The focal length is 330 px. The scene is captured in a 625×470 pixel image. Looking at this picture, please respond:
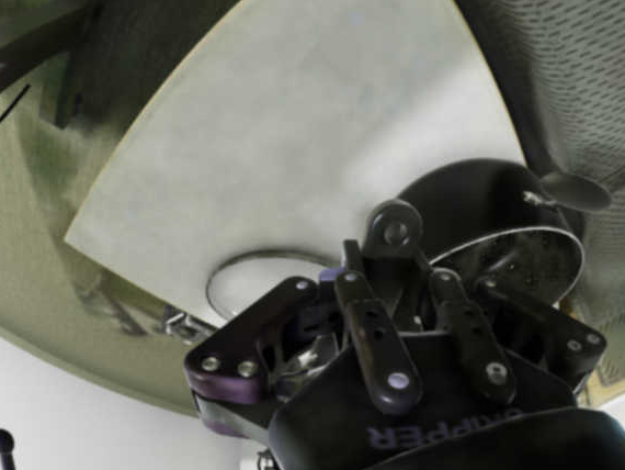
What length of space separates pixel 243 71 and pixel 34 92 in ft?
2.851

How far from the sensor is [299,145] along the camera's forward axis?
0.974 feet

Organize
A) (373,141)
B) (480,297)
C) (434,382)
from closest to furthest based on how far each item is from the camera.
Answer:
(434,382), (480,297), (373,141)

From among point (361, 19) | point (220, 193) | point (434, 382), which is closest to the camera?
point (434, 382)

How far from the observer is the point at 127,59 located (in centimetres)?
61.4

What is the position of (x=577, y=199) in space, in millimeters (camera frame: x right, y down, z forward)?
(203, -26, 195)

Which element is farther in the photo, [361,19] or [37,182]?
[37,182]

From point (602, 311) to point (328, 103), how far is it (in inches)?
40.20

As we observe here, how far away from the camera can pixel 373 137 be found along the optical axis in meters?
0.289

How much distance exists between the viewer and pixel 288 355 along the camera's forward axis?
0.114 meters

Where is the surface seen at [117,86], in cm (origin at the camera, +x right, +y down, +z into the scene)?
(-48.5, -36.4, 66.2)

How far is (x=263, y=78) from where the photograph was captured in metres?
0.247

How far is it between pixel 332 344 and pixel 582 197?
1.494ft

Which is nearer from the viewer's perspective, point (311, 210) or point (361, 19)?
point (361, 19)

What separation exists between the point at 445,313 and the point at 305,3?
22.5 centimetres

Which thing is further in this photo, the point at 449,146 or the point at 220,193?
the point at 220,193

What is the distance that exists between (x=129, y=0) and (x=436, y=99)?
26.93 inches

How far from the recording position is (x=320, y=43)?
225mm

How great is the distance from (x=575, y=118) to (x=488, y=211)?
22.8 centimetres

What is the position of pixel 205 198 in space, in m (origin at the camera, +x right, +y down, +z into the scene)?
(-0.117, -0.040, 0.346)

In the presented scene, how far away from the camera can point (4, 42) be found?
26.3 centimetres

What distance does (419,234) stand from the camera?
0.136 m

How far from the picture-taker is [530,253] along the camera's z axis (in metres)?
0.369
